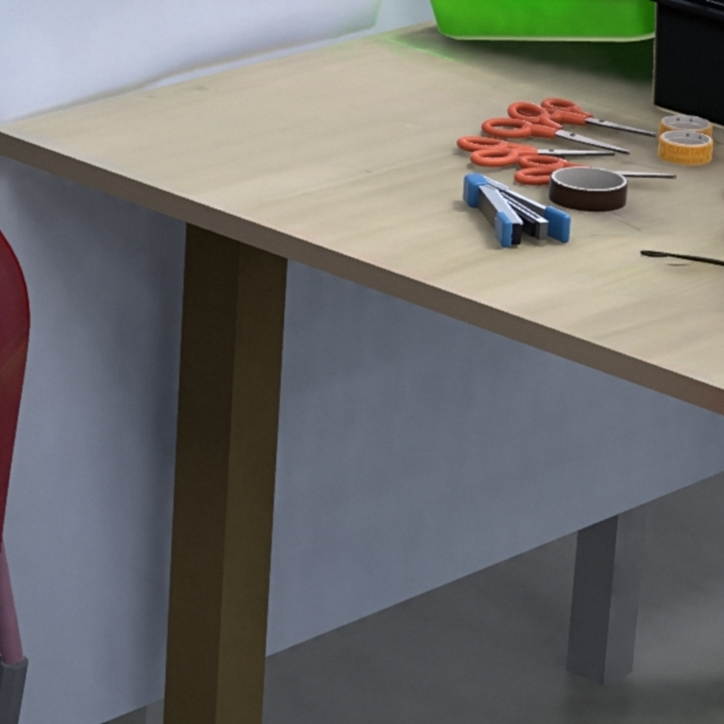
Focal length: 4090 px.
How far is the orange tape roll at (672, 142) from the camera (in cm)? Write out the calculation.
Actual size ~ 3.5 cm
Edges: (658, 147), (712, 147)
Apparent size = 712 - 658 = 54 px
Distance from the camera = focal length * actual size / apparent size = 4090 * 3.5 / 54 = 265.1 cm
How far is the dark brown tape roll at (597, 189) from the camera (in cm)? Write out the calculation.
Actual size ~ 4.8 cm
Edges: (549, 186), (627, 192)
Apparent size = sqrt((627 - 549)**2 + (192 - 186)**2) = 78 px
Distance from the camera = focal length * actual size / apparent size = 4090 * 4.8 / 78 = 251.7 cm
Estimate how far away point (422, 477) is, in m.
3.038
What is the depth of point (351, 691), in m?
3.376
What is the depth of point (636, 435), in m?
3.246
